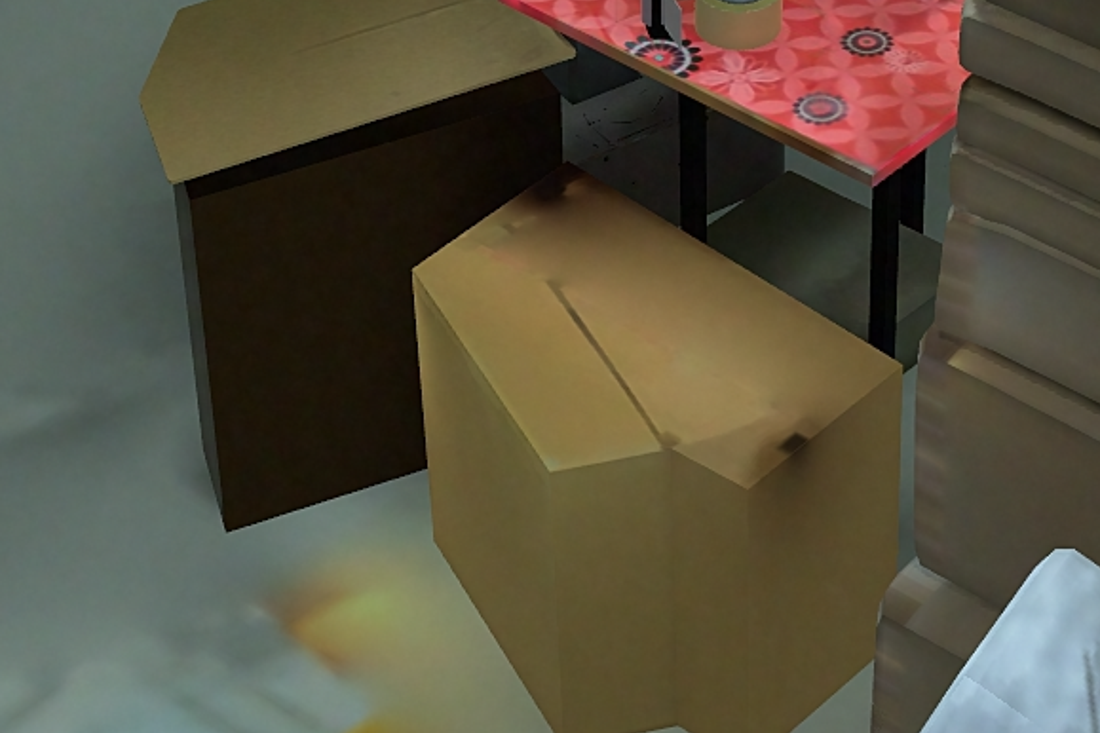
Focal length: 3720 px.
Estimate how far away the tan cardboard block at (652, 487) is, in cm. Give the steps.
Real size ≈ 65.6 cm
Opposite edges: (646, 732), (660, 216)
Size in pixels = √((660 - 646)² + (732 - 216)²) = 516 px
Distance = focal length · real size / size in pixels = 3720 · 65.6 / 516 = 472.9 cm
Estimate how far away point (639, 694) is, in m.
4.669
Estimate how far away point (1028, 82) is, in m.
4.089
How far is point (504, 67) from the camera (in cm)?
477.1
